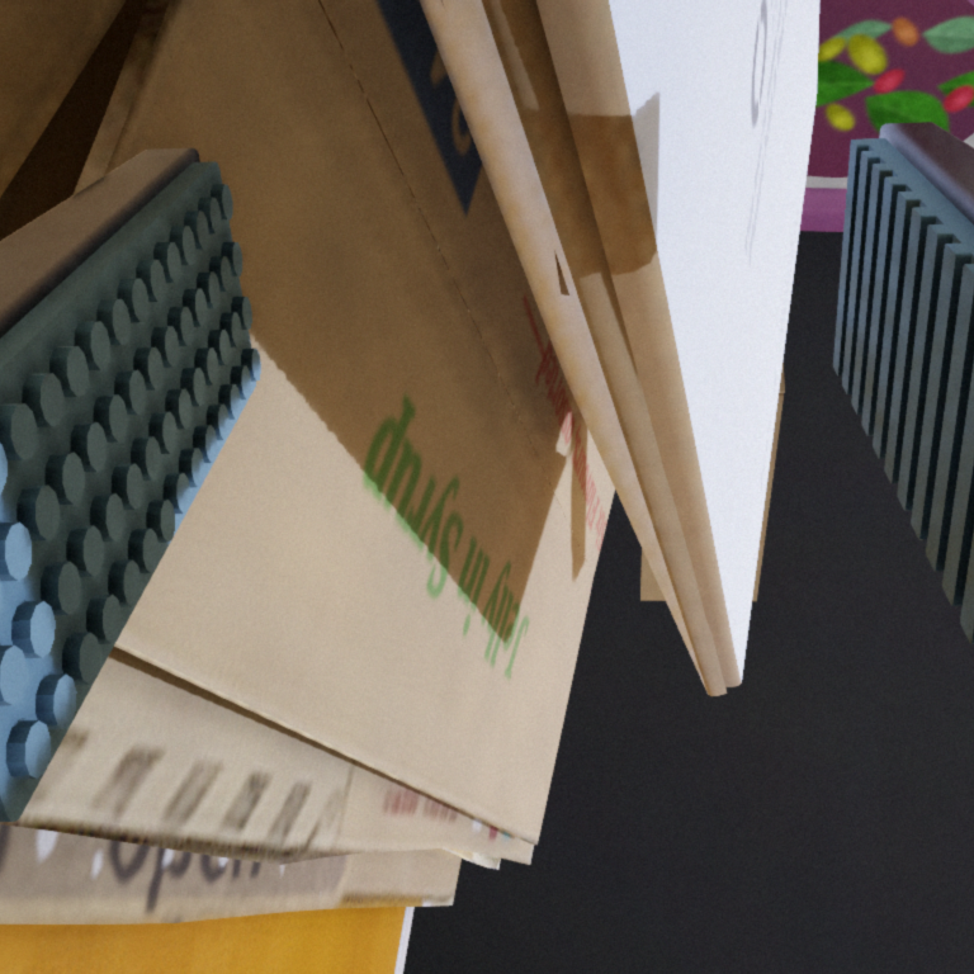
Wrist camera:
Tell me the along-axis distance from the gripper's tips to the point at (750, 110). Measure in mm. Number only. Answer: 91
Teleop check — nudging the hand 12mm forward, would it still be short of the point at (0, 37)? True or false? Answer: true
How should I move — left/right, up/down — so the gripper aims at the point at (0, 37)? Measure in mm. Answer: left by 60, then up by 16
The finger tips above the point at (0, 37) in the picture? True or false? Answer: false
